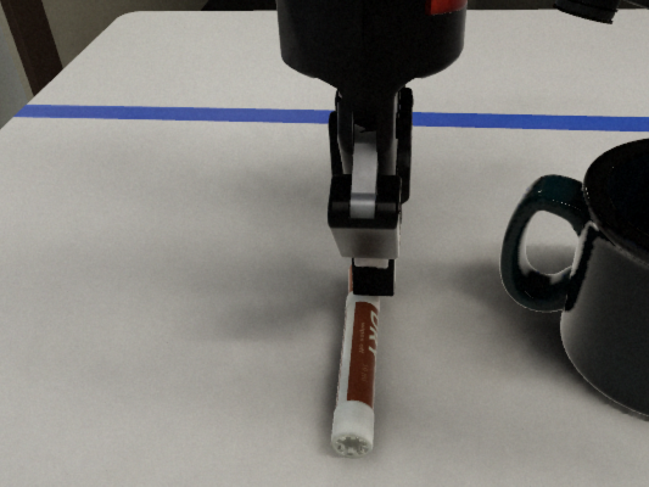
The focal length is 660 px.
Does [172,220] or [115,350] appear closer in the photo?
[115,350]

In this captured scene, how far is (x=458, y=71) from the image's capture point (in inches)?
23.48

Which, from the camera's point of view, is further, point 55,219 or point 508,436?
point 55,219

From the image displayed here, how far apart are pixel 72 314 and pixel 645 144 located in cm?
31.1

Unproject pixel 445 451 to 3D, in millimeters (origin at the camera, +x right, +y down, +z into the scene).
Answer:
(53, 91, 291)

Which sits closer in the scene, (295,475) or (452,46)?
(452,46)

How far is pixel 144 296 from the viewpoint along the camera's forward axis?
380 millimetres

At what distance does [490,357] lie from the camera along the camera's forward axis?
1.087 ft

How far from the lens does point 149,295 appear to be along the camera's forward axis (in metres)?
0.381

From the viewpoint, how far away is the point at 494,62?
0.607 m

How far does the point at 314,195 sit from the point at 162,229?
0.342ft

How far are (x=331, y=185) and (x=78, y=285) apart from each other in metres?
0.207

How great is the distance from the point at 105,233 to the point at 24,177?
0.109 m

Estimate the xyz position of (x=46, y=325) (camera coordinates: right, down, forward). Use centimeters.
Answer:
(-15.4, 4.6, 36.6)

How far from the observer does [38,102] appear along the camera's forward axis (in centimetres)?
59.1

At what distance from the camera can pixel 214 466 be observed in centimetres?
29.0

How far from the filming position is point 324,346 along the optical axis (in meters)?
0.343

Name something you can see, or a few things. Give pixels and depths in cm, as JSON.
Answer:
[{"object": "brown-red marker", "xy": [358, 340], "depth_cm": 32.1}]
